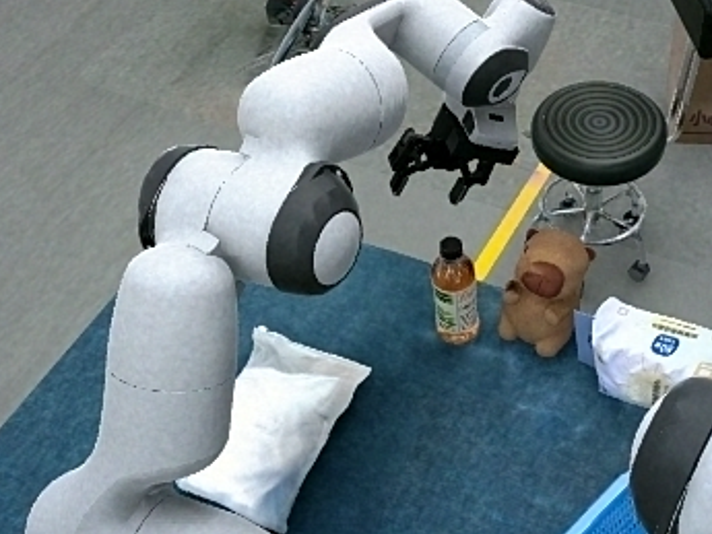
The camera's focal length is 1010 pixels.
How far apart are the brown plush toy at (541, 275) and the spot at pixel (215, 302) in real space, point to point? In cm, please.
63
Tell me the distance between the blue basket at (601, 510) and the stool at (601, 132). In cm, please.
118
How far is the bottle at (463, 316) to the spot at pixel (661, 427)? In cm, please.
86
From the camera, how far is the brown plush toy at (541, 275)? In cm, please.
138
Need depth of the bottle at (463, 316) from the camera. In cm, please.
145
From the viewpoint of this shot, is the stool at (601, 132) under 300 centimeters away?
Yes
